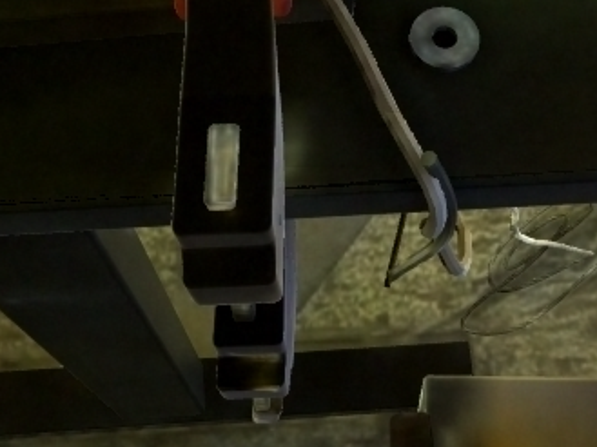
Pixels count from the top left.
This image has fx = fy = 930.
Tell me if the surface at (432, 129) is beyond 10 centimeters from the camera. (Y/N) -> Y
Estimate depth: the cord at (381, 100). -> 22.8 centimeters
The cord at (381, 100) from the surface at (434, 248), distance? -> 6.0 centimeters
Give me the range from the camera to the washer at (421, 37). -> 25.6 centimeters
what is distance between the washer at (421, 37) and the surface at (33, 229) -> 11.7 centimeters
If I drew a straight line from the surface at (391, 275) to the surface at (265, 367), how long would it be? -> 5.0 centimeters
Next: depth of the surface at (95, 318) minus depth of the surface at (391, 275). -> 27.9 centimeters
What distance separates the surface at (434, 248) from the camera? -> 27.1 centimeters
